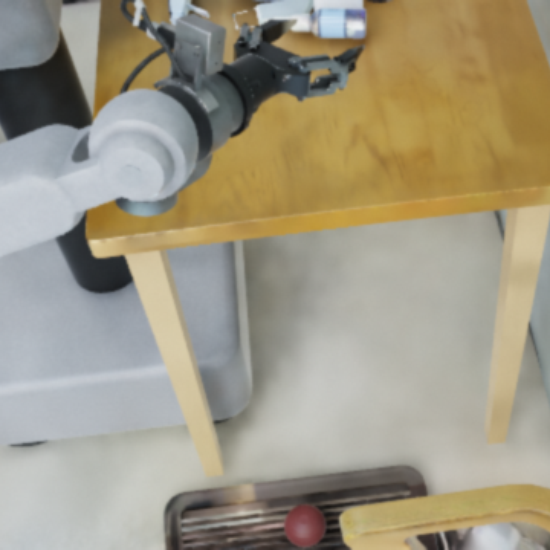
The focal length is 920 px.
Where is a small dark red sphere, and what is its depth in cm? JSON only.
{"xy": [297, 521], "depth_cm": 154.4}
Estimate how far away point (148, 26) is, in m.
0.812
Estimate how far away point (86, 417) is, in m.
1.627
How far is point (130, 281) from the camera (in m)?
1.633
